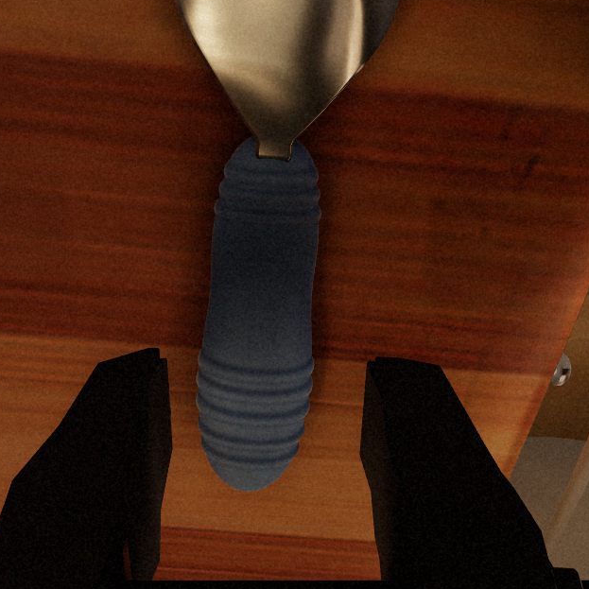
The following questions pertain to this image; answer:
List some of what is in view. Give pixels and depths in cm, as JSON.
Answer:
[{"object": "blue handled metal spoon", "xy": [250, 19], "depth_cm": 10.7}]

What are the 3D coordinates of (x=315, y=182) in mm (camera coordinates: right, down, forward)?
(3, -18, 127)

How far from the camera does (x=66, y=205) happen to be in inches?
5.61

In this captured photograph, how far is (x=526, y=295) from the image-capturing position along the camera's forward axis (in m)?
0.157

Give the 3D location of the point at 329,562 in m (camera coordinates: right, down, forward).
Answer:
(0.009, 0.070, 0.206)

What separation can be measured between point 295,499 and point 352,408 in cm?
3.3

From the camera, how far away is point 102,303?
0.156m

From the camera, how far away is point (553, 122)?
13.5cm

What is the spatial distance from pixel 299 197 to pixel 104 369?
4.1 centimetres

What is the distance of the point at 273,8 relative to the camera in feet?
0.347

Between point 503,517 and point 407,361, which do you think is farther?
point 407,361

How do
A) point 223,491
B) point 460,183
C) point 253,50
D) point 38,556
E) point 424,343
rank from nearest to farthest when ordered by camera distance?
point 38,556 < point 253,50 < point 460,183 < point 424,343 < point 223,491

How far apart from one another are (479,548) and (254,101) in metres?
0.068

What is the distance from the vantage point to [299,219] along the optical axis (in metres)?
0.132

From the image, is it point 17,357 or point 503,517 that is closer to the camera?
point 503,517

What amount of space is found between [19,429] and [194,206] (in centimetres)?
7.2

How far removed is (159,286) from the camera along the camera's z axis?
0.154 metres

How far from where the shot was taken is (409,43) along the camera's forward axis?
0.127 metres
